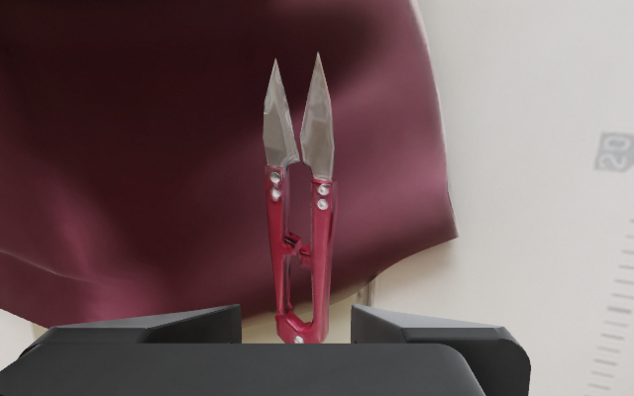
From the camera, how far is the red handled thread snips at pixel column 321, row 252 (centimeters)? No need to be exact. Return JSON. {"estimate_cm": 16}
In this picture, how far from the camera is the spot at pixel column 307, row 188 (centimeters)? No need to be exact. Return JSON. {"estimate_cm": 16}
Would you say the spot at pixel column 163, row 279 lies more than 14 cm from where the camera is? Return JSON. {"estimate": true}
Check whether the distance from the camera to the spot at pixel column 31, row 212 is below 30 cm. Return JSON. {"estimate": true}
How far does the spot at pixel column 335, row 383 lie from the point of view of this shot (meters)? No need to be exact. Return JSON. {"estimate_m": 0.07}
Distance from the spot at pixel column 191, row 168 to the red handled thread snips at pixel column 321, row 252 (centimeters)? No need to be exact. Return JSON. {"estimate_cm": 5}
